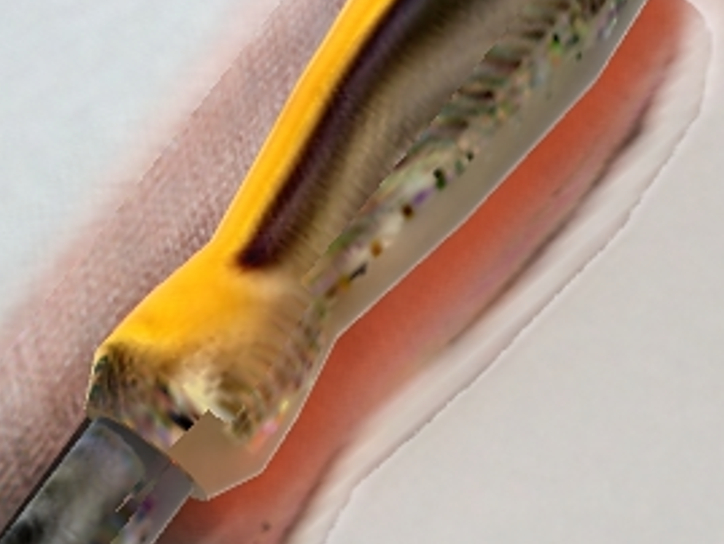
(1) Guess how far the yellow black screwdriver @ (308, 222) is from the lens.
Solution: 148 mm.
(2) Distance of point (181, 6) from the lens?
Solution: 178 mm.
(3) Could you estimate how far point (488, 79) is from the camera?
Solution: 152 mm.
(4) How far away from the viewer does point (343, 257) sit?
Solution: 149 mm.
